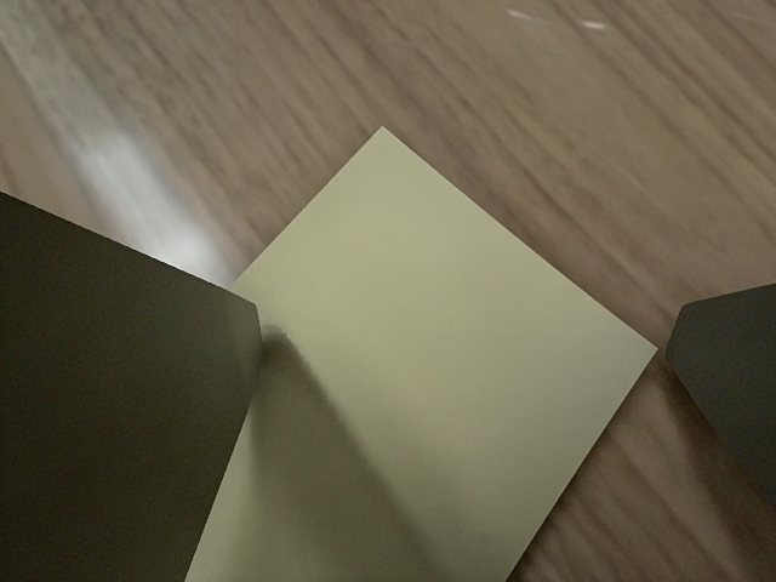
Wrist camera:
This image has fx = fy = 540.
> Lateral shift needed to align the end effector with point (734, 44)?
69mm to the right
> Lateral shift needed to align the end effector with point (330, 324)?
25mm to the left
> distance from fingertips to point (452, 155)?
43mm
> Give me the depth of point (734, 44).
129mm
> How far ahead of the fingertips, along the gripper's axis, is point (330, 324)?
5mm
